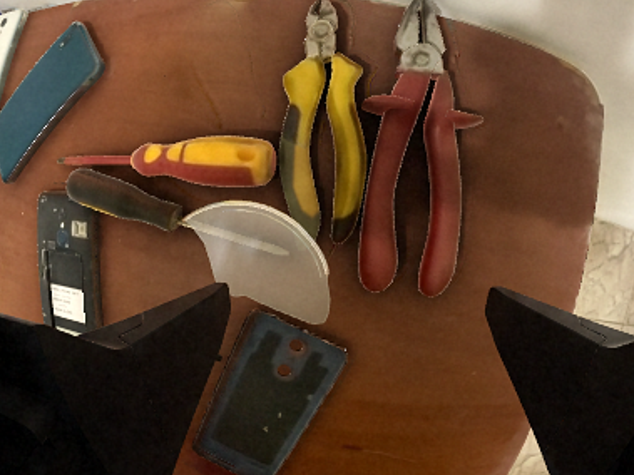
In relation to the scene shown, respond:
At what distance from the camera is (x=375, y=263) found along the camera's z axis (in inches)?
7.52

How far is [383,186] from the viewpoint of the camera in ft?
0.613

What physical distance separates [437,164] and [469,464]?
0.765ft

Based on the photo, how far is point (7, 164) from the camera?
0.717 feet

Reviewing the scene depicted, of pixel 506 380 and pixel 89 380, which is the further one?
pixel 506 380

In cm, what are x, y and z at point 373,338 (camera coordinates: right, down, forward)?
(3.6, 6.6, 21.6)

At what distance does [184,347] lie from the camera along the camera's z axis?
0.079m

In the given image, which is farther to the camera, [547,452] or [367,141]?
[367,141]

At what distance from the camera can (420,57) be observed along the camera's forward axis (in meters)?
0.180

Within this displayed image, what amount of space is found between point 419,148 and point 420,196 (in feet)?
0.100

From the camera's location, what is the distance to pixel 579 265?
201 millimetres

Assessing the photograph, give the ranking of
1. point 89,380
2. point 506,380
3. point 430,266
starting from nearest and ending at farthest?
1. point 89,380
2. point 430,266
3. point 506,380

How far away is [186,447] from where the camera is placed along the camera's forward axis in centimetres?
23.6

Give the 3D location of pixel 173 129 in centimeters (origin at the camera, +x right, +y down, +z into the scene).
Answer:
(-9.8, -7.3, 21.5)

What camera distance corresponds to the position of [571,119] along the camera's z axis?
0.634 ft

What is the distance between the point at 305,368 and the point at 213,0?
0.268m

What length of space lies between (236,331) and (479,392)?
17.6cm
